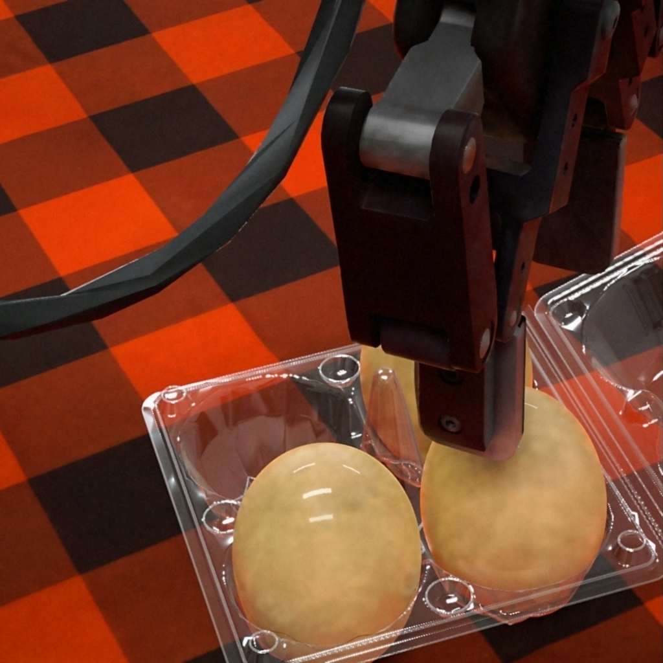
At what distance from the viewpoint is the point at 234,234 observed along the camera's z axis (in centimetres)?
24.8

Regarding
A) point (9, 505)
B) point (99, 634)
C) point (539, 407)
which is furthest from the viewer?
point (9, 505)

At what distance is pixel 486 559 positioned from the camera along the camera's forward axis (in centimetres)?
41.7

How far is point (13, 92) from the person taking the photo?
650 mm

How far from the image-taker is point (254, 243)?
0.574 m

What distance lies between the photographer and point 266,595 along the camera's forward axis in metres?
0.407

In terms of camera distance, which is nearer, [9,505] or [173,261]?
[173,261]

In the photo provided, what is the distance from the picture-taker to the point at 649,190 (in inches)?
22.98

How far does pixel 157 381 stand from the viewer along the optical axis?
20.72 inches

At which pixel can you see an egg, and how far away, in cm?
[313,503], 39.9 cm

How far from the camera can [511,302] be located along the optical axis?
34.0 centimetres

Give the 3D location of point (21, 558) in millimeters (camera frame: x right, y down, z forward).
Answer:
(-82, 60, 477)

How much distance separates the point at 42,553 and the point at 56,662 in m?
0.038

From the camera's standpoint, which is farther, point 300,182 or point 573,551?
point 300,182

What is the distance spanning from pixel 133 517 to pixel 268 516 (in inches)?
3.62

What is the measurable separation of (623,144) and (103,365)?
197 mm

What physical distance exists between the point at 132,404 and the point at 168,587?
7.2 centimetres

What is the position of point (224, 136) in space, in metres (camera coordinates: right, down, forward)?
(-0.037, -0.067, 0.621)
